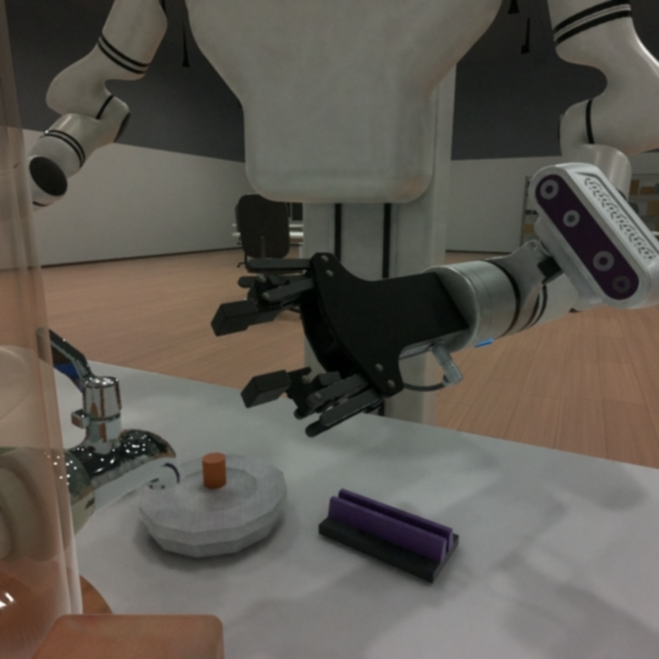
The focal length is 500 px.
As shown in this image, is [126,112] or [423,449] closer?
[423,449]

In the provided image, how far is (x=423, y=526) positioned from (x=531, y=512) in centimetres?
10.2

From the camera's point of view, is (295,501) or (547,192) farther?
(295,501)

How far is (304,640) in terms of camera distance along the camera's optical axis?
25.9 centimetres

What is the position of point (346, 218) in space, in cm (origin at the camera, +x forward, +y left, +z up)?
(74.1, -2.5, 16.6)

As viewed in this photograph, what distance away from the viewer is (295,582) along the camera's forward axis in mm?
300

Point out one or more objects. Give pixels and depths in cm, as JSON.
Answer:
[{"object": "holder", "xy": [408, 543], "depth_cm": 31.6}, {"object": "lid", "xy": [203, 504], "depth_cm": 33.6}]

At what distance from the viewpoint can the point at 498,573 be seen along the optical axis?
30.8 cm

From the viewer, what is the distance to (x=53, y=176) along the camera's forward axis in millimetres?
616

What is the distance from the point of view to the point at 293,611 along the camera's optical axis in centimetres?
27.8

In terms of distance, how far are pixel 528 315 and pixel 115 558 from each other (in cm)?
31.6

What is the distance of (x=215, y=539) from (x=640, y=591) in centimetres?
25.7

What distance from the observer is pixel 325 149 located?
0.547 metres

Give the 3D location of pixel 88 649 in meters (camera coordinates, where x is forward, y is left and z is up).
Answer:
(0.087, 0.042, -0.056)

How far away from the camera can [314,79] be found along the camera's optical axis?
0.535m

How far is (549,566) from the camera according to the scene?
0.315 meters

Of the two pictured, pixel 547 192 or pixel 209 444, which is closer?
pixel 547 192

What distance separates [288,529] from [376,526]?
0.064m
